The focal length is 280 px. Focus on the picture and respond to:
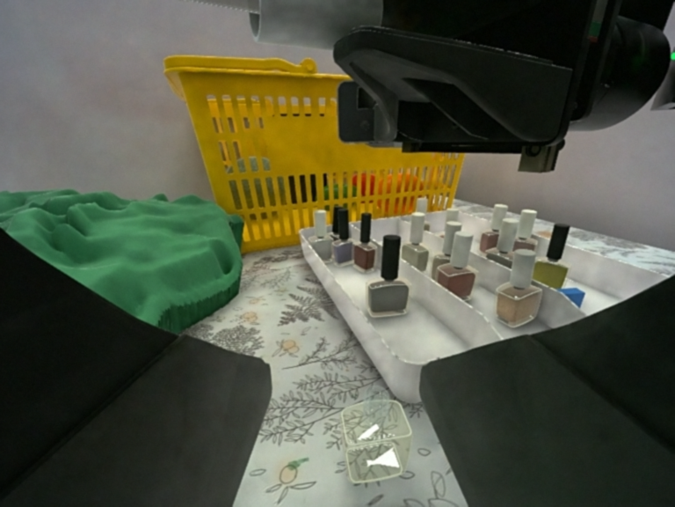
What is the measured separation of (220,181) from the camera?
0.35 meters

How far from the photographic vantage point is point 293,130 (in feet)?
1.17

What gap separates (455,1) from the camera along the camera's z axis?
0.08 m

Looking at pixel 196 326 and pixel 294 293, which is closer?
pixel 196 326

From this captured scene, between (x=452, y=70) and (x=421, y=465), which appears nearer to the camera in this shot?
(x=452, y=70)

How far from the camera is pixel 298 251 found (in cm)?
40.7

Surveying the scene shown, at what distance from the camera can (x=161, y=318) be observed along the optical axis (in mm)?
214

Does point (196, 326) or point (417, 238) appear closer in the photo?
point (196, 326)

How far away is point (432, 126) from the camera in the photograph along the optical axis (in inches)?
5.45

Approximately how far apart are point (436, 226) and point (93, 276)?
42.7cm

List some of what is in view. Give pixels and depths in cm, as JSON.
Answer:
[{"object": "dark red nail polish bottle", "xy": [362, 256], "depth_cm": 32.3}, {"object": "small clear bottle", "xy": [377, 442], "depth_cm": 12.0}, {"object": "yellow shopping basket", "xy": [296, 139], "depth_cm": 36.1}]

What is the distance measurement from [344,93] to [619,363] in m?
0.21

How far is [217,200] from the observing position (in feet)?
1.18

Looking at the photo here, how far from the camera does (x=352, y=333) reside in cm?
23.4

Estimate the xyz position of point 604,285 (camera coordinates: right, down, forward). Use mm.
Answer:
(265, 32, 276)

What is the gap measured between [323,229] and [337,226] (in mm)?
23

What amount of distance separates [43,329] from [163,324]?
23.0 centimetres

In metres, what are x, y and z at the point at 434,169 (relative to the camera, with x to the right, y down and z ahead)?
(0.161, -0.139, 0.460)
